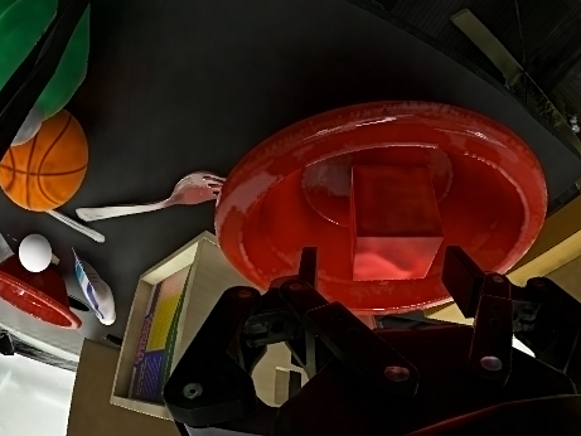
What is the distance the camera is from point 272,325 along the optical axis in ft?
0.390

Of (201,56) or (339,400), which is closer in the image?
(339,400)

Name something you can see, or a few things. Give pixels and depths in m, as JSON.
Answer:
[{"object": "silver fork", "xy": [197, 193], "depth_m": 0.211}, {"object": "red block", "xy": [390, 207], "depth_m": 0.162}, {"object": "white ball", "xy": [35, 258], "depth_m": 0.265}, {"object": "toothpaste tube", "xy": [100, 291], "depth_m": 0.317}, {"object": "red bowl", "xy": [44, 287], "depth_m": 0.325}]

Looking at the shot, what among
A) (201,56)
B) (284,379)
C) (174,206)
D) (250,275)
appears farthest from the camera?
(284,379)

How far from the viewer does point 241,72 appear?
0.143m

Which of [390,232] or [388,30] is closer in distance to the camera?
[388,30]

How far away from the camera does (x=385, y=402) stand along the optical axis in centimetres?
6.4

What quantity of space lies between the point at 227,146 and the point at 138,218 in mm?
116

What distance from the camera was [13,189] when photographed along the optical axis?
0.129m

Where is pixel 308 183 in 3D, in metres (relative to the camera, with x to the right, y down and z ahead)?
(0.011, -0.021, 0.198)

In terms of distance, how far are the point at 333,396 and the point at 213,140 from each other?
14.8 centimetres

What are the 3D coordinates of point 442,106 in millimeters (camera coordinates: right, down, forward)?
(50, -38, 96)

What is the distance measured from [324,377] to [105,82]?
0.174 m

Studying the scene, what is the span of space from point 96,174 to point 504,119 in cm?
26.5

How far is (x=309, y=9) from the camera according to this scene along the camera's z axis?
0.116m

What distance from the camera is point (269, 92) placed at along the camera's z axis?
5.95 inches

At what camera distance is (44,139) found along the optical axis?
13.1 cm

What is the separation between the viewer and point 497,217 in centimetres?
15.5
